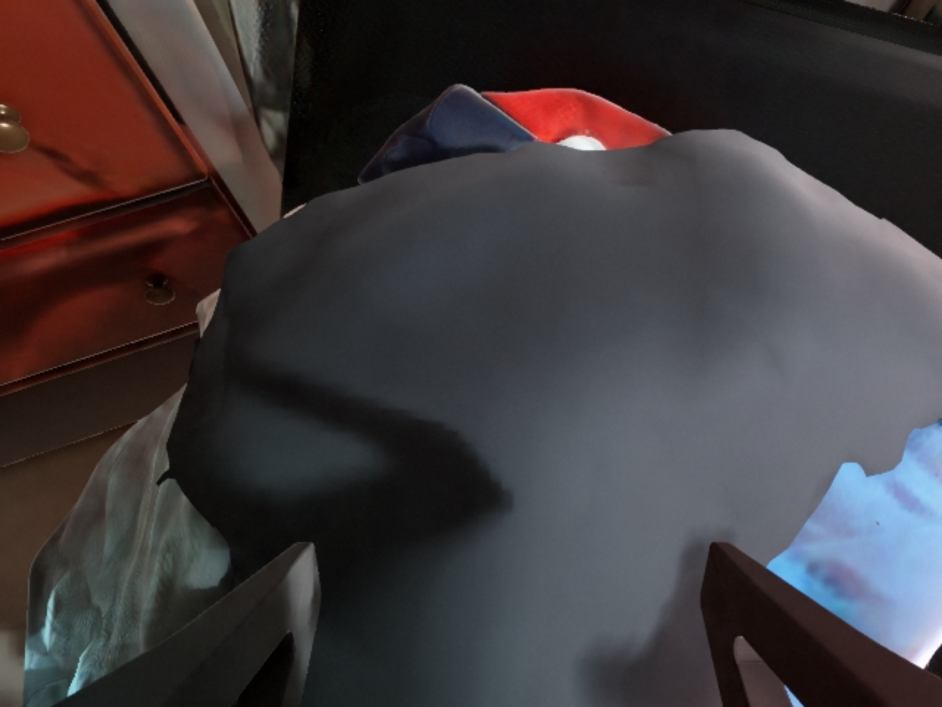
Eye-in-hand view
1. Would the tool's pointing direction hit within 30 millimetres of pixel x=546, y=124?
no
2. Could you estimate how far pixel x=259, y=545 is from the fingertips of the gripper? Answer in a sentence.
The separation between the fingertips and pixel x=259, y=545 measures 120 millimetres.
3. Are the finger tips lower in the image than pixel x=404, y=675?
No.
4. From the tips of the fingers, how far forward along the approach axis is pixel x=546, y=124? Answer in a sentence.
The forward distance from the fingertips along the gripper's pointing direction to pixel x=546, y=124 is 398 millimetres.
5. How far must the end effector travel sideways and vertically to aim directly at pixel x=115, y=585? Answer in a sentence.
Relative to where the gripper currently aims, pixel x=115, y=585 lies 231 millimetres left and 204 millimetres down.
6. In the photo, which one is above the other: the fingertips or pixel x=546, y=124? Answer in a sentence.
Pixel x=546, y=124 appears above the fingertips in the photo.
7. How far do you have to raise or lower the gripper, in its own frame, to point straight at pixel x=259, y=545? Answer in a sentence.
The TCP, moving up or down in the gripper's own frame to center on pixel x=259, y=545, needs to go 60 millimetres down.
